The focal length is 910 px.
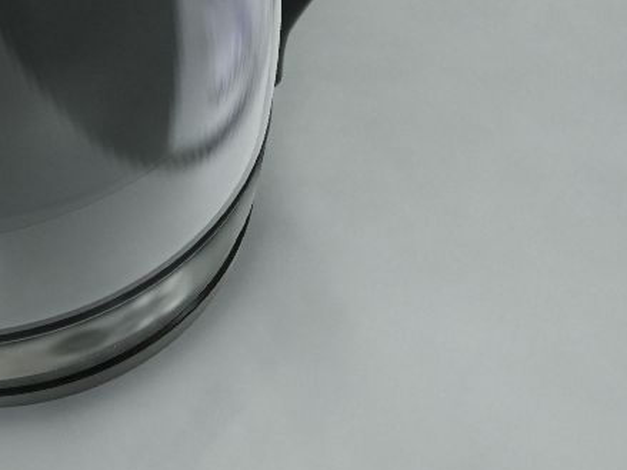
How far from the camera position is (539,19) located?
1.172 ft

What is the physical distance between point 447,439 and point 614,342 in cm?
6.5

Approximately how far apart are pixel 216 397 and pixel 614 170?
6.39 inches

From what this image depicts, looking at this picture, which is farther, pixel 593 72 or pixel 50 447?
pixel 593 72

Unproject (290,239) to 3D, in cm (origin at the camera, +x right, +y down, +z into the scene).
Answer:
(-0.7, 0.1, 29.4)

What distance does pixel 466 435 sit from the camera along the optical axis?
26.4cm

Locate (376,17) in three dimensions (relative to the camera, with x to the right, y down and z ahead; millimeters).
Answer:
(24, -83, 350)

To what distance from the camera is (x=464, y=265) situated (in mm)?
295

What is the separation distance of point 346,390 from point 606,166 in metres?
0.129

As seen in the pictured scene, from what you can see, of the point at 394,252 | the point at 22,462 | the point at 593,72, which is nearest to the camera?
the point at 22,462

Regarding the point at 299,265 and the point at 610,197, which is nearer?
the point at 299,265

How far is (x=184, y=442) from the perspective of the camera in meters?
0.255

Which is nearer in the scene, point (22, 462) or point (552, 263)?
point (22, 462)

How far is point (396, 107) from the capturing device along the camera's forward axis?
0.327 m

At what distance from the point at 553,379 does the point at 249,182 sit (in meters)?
0.114

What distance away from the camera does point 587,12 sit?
1.187 feet

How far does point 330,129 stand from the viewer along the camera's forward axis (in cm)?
31.9

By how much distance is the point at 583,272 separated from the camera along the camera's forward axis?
0.297 metres

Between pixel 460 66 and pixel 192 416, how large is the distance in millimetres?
167

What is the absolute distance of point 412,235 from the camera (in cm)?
29.9

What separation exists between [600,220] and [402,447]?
0.359 ft

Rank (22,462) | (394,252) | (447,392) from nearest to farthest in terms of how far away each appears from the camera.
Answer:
1. (22,462)
2. (447,392)
3. (394,252)

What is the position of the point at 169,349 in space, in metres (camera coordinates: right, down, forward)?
(-0.043, 0.034, 0.270)
